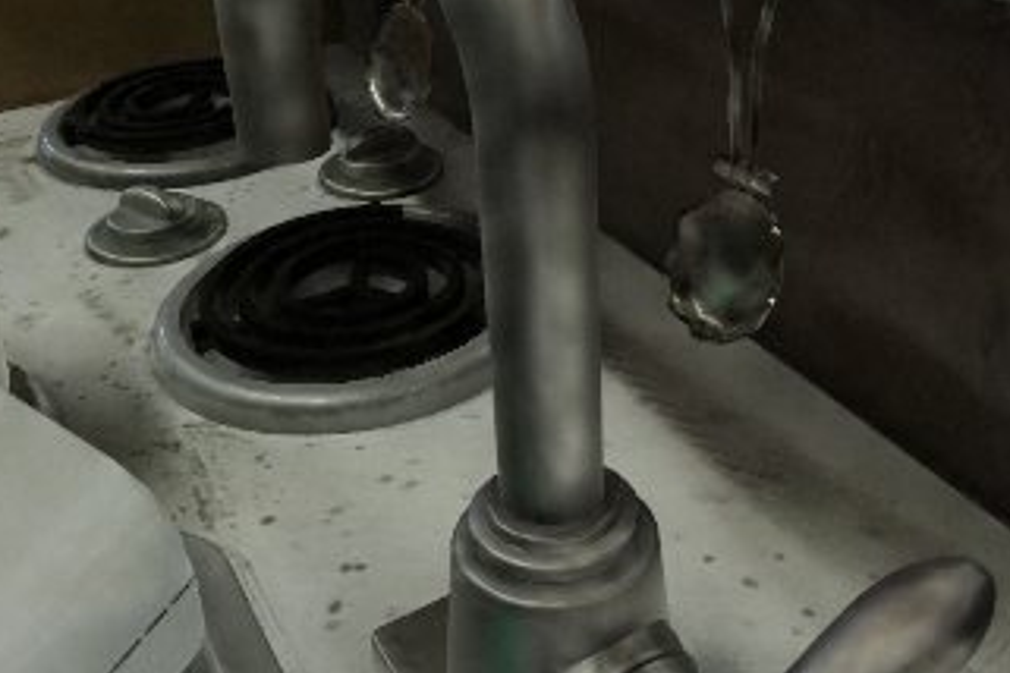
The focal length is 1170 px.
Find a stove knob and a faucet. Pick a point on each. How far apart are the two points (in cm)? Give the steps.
Stove knob: pixel (140, 215), depth ≈ 45.5 cm
Faucet: pixel (545, 316), depth ≈ 18.5 cm
Offset in the image plane ≈ 17.9 cm
Depth offset = 45.5 − 18.5 = 27.0 cm
Distance = √(offset in the image plane² + depth offset²) = √(17.9² + 27.0²) = 32.4 cm
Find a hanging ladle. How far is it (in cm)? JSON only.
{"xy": [740, 231], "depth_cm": 28.8}
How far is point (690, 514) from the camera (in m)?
0.317
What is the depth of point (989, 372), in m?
0.300
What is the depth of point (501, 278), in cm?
18.4
